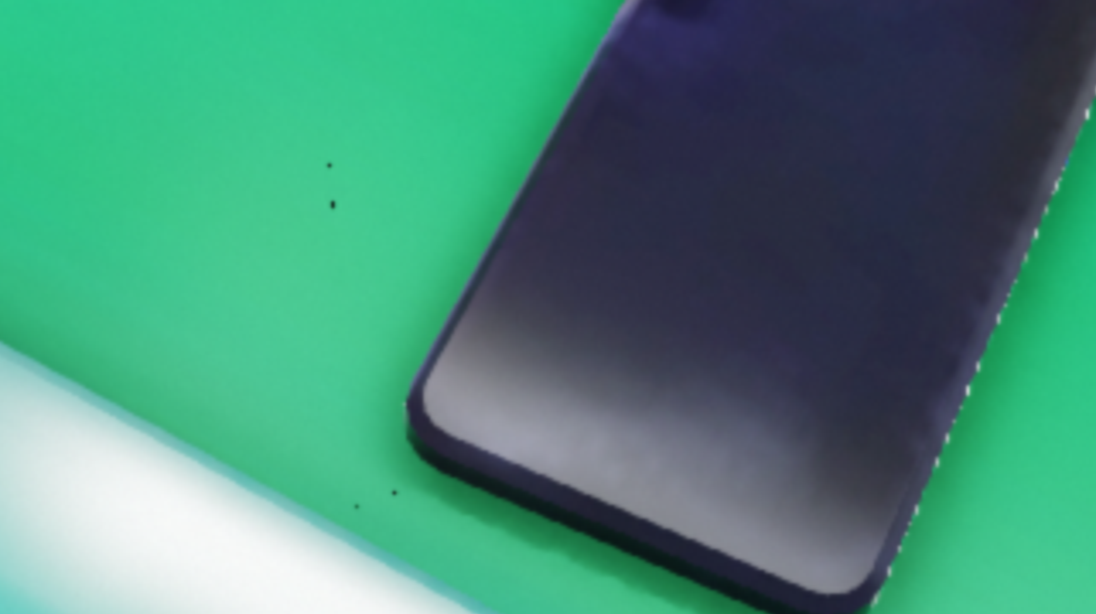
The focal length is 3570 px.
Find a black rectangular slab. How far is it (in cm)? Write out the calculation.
Pixel: (804, 141)
Endpoints: (591, 61), (1027, 250)
Apparent size = sqrt((1027 - 591)**2 + (250 - 61)**2) = 475 px
Actual size ~ 8.0 cm
Depth = focal length * actual size / apparent size = 3570 * 8.0 / 475 = 60.1 cm
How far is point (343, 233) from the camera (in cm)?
58.7
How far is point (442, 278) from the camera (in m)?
0.585
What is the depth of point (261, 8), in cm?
61.3
